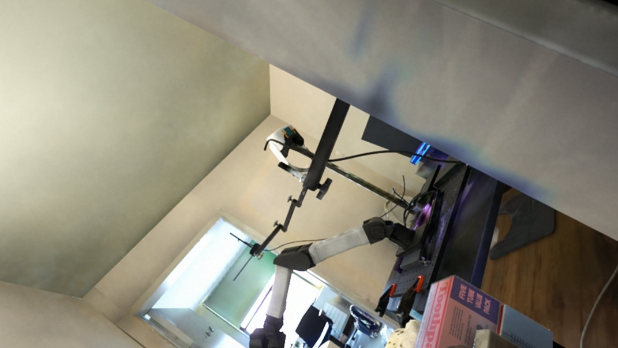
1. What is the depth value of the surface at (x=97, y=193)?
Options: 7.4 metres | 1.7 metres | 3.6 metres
1.7 metres
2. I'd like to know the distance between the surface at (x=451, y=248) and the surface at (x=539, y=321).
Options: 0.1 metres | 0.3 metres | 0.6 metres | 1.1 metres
1.1 metres
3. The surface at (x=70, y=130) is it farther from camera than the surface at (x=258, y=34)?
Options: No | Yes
Yes
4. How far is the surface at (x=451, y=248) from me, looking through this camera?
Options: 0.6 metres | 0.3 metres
0.6 metres
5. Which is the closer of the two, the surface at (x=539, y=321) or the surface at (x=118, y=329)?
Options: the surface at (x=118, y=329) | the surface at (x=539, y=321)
the surface at (x=539, y=321)
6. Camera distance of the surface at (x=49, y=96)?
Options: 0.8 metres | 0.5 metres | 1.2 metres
1.2 metres
